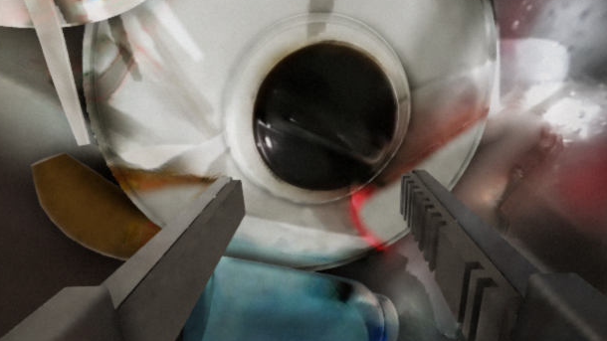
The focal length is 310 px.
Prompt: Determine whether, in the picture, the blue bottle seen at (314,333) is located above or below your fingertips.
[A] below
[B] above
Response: [A]

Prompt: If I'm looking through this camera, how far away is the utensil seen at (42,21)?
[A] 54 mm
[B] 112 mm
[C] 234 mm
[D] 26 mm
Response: [B]

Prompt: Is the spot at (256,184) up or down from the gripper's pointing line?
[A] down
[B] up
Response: [A]

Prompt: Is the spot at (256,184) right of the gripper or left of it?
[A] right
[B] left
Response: [B]

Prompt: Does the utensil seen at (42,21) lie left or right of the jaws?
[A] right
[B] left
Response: [B]

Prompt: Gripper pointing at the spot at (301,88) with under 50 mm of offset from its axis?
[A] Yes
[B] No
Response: [A]

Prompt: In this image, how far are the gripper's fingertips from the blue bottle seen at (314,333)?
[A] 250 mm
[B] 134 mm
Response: [B]

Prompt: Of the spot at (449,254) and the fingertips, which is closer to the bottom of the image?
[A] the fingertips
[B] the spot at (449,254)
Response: [B]

